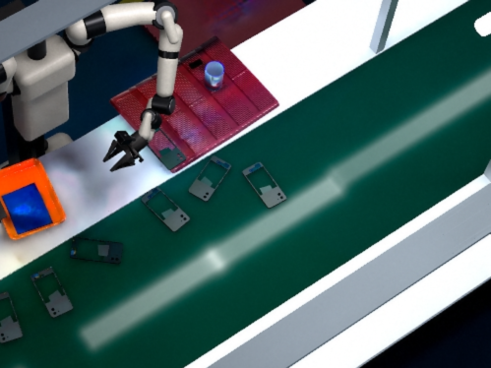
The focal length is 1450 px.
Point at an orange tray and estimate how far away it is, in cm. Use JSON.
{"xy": [3, 183], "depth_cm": 465.6}
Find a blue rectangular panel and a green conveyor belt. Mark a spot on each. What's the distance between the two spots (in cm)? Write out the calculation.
Blue rectangular panel: pixel (21, 209), depth ≈ 461.3 cm
Green conveyor belt: pixel (176, 295), depth ≈ 450.3 cm
Offset in the image plane ≈ 56.3 cm
Depth offset = 461.3 - 450.3 = 11.0 cm
Distance = √(offset in the image plane² + depth offset²) = √(56.3² + 11.0²) = 57.4 cm
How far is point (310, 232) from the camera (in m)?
4.63
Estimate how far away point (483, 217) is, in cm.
341.1
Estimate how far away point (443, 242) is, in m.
3.38
